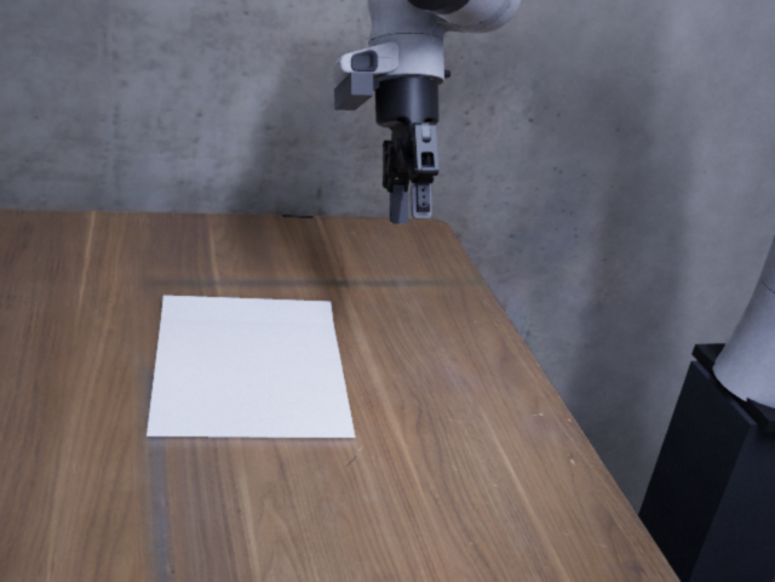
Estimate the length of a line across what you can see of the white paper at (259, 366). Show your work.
Actual size ≈ 21.7 cm
Edges: (155, 366), (342, 367)
Size in the image = √((342 − 155)² + (367 − 366)²) = 187 px
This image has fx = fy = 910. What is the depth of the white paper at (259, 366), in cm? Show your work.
Distance = focal length × actual size / size in the image = 910 × 21.7 / 187 = 105.6 cm
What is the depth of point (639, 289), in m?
1.68
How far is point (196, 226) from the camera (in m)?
1.38
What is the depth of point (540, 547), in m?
0.87
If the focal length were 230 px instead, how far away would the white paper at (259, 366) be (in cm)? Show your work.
Distance = focal length × actual size / size in the image = 230 × 21.7 / 187 = 26.7 cm
